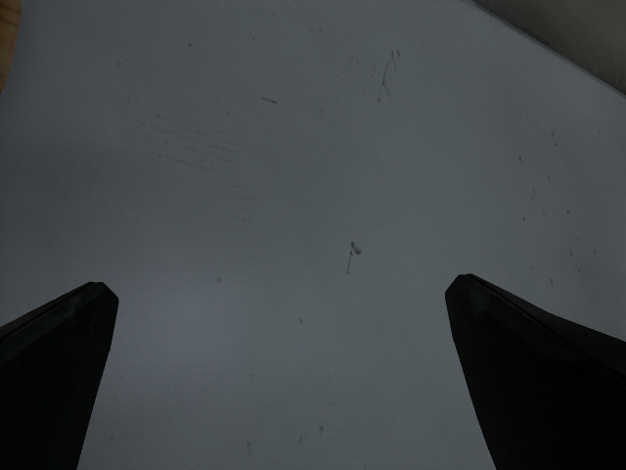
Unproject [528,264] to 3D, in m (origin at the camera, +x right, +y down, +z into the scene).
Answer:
(0.194, 0.027, 0.475)

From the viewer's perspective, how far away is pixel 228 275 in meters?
0.289

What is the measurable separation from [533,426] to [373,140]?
0.307m

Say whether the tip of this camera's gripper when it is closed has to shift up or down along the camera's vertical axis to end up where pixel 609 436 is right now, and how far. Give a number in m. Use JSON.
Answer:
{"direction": "down", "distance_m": 0.021}

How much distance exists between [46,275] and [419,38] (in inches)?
14.44

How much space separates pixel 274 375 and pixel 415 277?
138 millimetres

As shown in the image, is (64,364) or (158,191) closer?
(64,364)

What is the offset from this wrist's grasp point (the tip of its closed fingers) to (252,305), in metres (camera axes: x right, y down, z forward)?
(-0.025, 0.030, 0.152)

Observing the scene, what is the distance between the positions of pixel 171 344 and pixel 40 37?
16.5cm

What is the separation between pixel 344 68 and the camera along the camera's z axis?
0.395 metres

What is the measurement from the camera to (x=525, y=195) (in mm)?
504

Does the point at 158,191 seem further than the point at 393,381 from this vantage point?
No

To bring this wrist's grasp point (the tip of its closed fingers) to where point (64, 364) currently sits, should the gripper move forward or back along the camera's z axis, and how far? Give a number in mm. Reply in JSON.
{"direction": "back", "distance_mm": 20}

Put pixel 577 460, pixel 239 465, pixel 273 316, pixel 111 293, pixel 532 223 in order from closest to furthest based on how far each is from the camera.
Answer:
pixel 577 460 → pixel 111 293 → pixel 239 465 → pixel 273 316 → pixel 532 223

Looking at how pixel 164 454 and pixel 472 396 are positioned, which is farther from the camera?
pixel 164 454

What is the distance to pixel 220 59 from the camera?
12.84 inches

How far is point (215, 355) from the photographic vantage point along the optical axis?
273 millimetres

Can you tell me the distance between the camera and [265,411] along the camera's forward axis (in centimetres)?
28.1

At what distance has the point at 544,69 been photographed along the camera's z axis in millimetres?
605

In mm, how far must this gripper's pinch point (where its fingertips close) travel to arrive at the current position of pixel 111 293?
47

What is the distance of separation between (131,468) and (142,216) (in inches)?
4.64

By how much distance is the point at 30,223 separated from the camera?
237 millimetres

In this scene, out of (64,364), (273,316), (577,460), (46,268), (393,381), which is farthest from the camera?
(393,381)

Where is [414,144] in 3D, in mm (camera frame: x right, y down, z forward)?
(81, -72, 421)

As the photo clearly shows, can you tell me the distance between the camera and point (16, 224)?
233 millimetres

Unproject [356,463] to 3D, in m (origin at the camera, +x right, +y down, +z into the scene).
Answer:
(0.025, 0.133, 0.307)

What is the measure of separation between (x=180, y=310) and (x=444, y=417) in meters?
0.201
